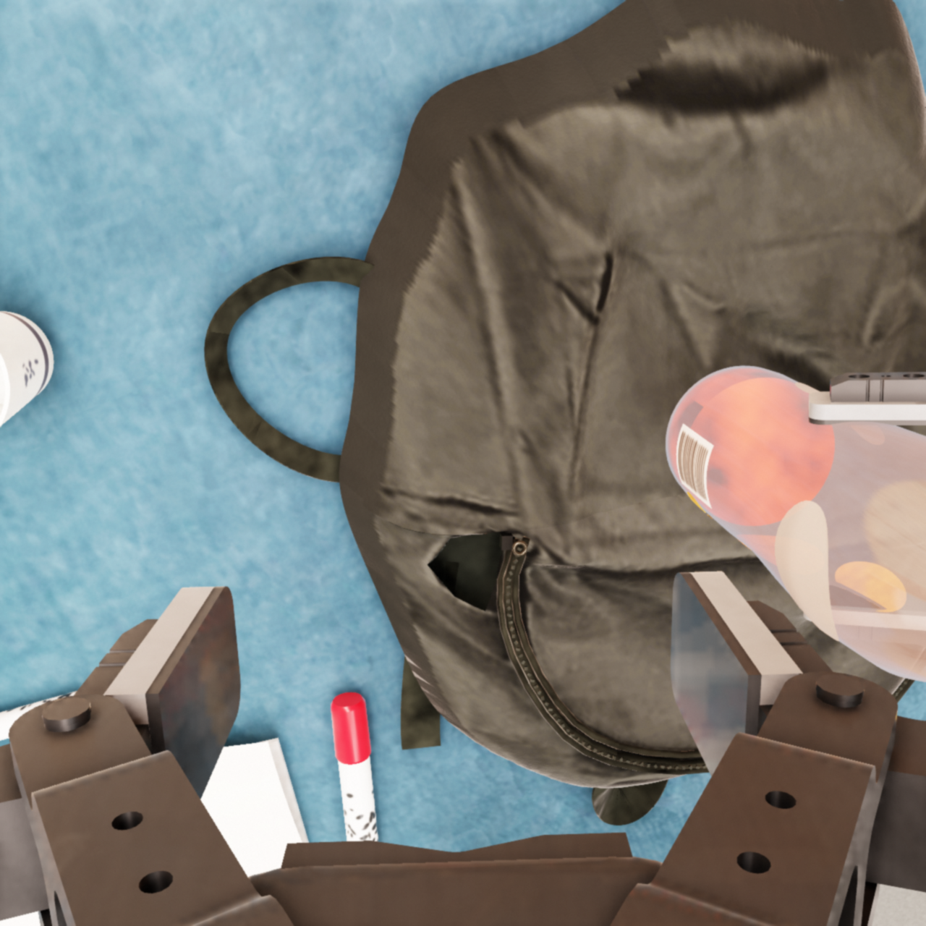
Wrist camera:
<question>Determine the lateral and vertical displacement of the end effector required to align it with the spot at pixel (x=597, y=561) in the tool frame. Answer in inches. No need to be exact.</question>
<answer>right by 3 inches, down by 5 inches</answer>
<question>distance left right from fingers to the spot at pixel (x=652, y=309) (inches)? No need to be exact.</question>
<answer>right by 4 inches</answer>
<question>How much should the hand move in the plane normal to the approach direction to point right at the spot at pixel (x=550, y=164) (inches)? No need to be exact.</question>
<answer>right by 2 inches, up by 4 inches</answer>
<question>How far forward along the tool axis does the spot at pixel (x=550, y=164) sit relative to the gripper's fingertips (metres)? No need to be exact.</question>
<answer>approximately 0.36 metres</answer>
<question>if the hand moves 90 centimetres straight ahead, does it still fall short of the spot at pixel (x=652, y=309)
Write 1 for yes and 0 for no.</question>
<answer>0</answer>
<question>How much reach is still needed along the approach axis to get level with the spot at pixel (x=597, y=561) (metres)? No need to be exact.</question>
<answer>approximately 0.34 metres</answer>
